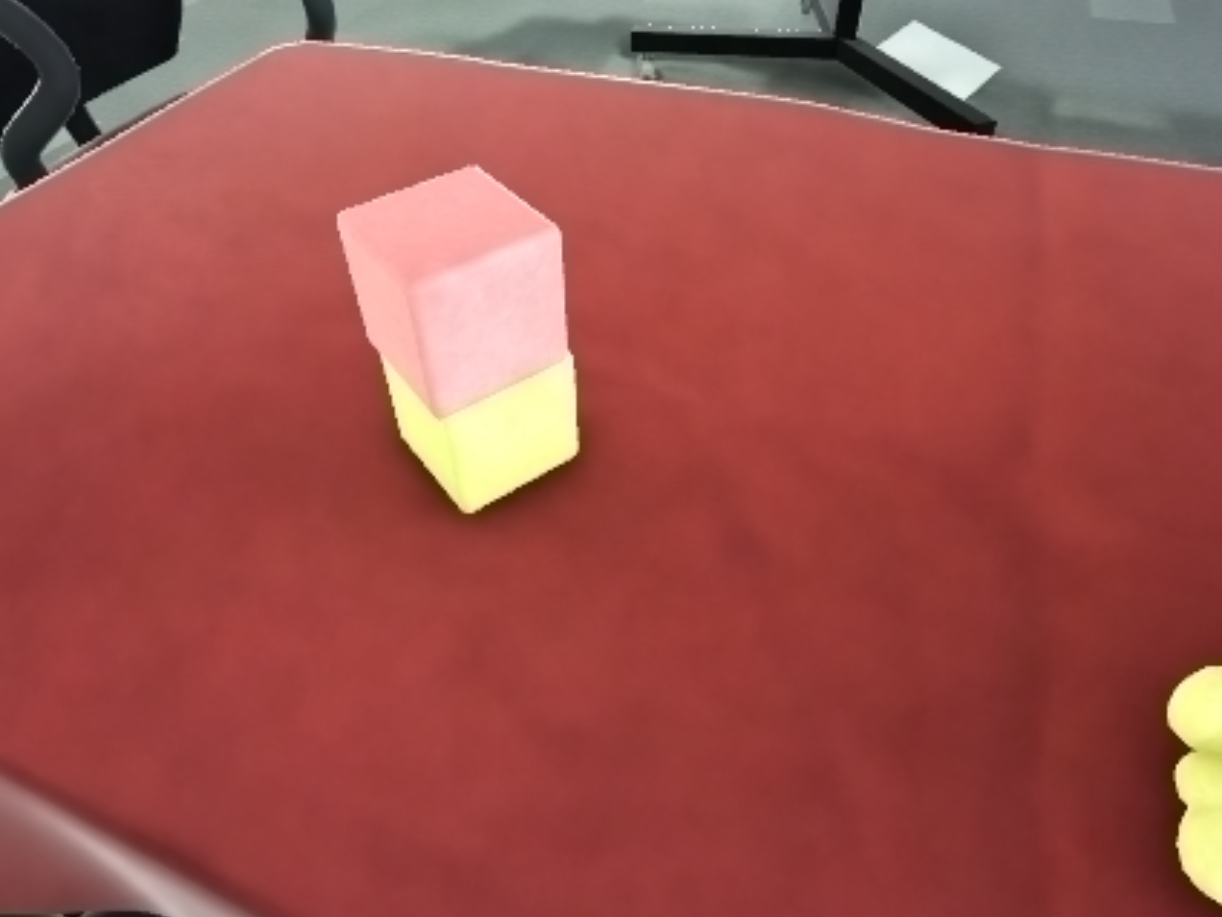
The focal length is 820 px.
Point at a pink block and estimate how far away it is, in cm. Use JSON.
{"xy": [494, 309], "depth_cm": 28.7}
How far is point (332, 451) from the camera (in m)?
0.38
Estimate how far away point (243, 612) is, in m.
0.32
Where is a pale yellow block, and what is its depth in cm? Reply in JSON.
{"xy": [540, 439], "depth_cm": 34.7}
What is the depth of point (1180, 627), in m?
0.30
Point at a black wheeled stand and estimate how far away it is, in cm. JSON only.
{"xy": [969, 122], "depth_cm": 189.0}
